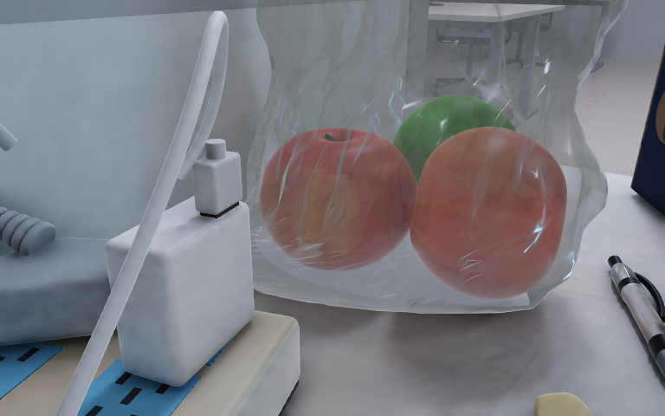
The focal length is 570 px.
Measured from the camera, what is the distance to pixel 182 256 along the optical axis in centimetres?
15.8

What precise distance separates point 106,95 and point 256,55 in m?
0.103

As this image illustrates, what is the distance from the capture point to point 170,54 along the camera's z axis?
0.895 feet

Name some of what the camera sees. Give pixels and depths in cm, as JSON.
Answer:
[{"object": "pen", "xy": [635, 302], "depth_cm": 26.0}]

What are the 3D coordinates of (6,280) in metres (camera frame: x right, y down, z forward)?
(-0.106, 0.023, 0.185)

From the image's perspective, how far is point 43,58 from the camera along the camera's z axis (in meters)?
0.220

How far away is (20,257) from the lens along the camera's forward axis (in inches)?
7.86

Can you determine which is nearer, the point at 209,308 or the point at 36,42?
the point at 209,308

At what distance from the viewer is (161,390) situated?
0.169 meters

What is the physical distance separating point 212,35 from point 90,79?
0.448ft

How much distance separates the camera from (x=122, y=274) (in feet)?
0.361

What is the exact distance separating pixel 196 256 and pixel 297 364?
0.068 metres

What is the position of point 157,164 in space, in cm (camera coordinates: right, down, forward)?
(-8.6, -2.1, 28.0)

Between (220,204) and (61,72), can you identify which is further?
(61,72)

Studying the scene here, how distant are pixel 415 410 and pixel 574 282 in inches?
5.27

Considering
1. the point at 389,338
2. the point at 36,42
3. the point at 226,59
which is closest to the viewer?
the point at 226,59

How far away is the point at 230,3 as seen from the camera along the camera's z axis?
29.9 cm

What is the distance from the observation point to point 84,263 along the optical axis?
7.70 inches
